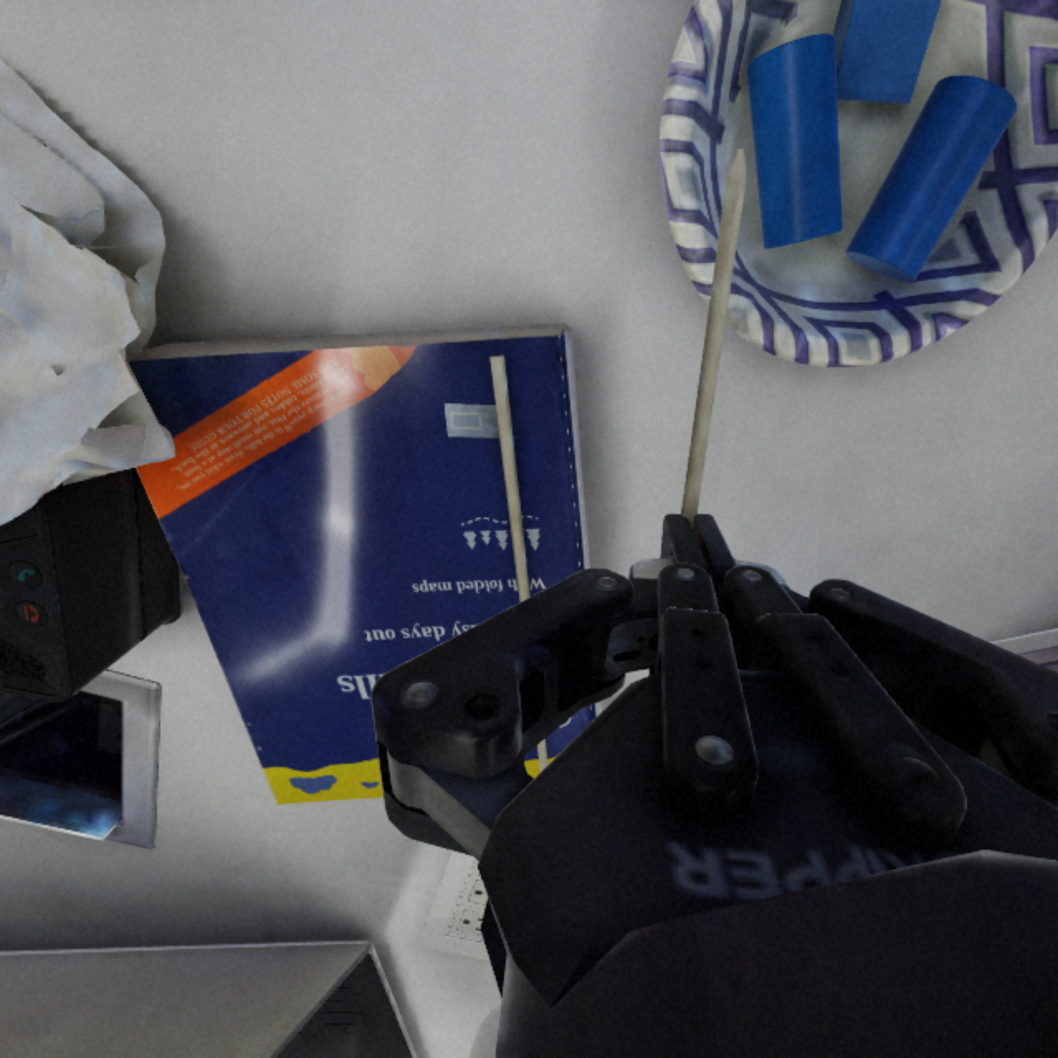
How wide do my fingers need to spread to hold the blue cylinder @ (x=807, y=171)?

0.029 m.

Say which is more distant from the camera: the wooden skewer @ (x=703, y=417) or the blue cylinder @ (x=807, y=171).

The blue cylinder.

distance camera the crumpled white tissue

0.196 m.

